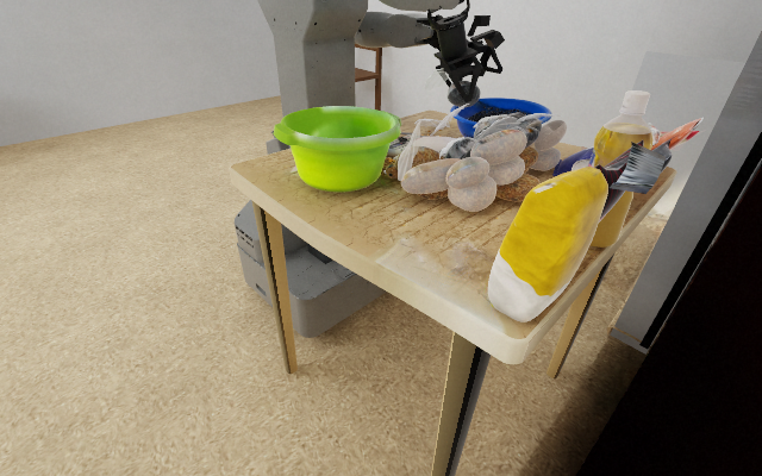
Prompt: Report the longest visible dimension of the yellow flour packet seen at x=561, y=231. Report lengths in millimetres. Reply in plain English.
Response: In the real world, the longest dimension of the yellow flour packet seen at x=561, y=231 is about 210 mm.

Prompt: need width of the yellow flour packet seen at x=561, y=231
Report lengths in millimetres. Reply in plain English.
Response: The span of the yellow flour packet seen at x=561, y=231 from edge to edge is 106 mm.

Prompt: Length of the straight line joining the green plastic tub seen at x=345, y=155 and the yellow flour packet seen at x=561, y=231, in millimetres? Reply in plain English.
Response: The Euclidean distance from the green plastic tub seen at x=345, y=155 to the yellow flour packet seen at x=561, y=231 measures 467 mm.

